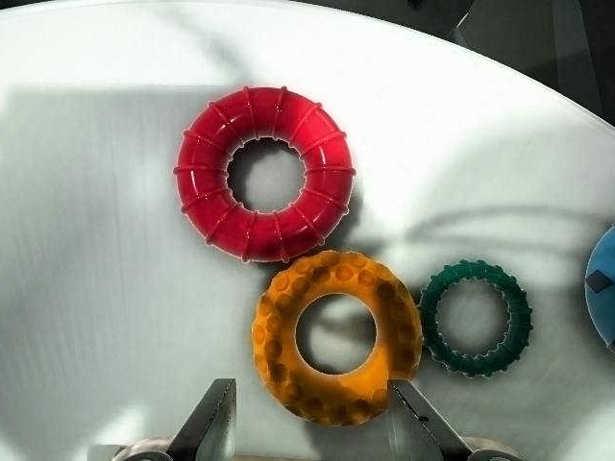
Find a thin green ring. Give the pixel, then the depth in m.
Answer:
[435, 339], 0.155 m

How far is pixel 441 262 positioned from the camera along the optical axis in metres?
0.170

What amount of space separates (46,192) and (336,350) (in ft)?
0.616

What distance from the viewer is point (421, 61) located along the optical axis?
0.178 m

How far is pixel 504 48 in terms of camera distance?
0.847 meters

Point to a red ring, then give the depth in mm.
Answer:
[326,136], 143 mm

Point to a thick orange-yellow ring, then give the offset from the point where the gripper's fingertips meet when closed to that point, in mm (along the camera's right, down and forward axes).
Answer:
[290,389], offset (-9, 20, 43)

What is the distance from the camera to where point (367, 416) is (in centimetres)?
13.9

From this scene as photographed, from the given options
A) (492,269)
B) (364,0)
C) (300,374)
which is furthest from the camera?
(364,0)

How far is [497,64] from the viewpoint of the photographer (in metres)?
0.181

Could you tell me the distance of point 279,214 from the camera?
144mm

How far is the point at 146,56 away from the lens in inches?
6.56

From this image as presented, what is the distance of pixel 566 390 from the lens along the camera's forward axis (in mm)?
169

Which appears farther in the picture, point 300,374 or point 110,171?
point 110,171

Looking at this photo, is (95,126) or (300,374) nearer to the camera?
(300,374)

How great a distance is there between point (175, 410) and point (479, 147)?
23.2 centimetres

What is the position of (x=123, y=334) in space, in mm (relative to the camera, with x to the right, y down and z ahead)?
(-102, 58, 154)

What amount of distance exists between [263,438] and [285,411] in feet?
0.060

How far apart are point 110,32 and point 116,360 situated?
19.2 cm

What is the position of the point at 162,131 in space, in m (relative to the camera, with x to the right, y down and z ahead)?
(-0.085, -0.058, 0.164)
